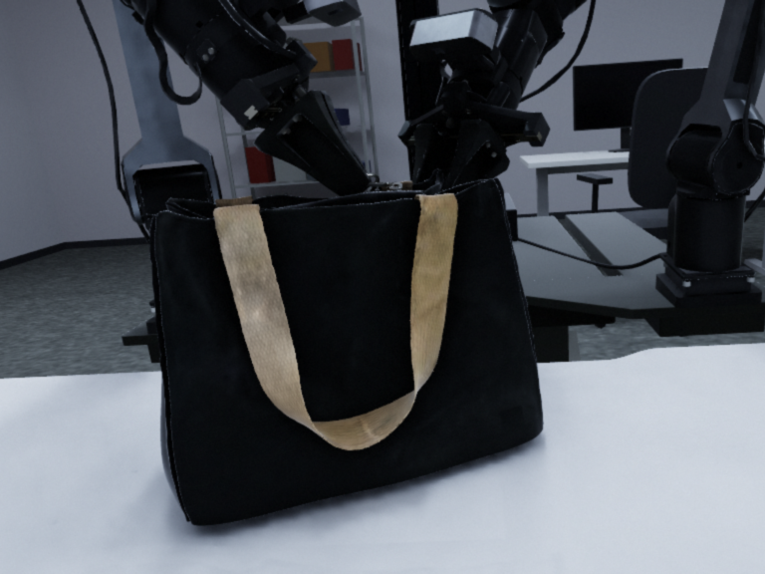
Input: Grasp planning: width of the black bag seen at column 335, row 306 in cm?
Output: Best guess: 23.2 cm.
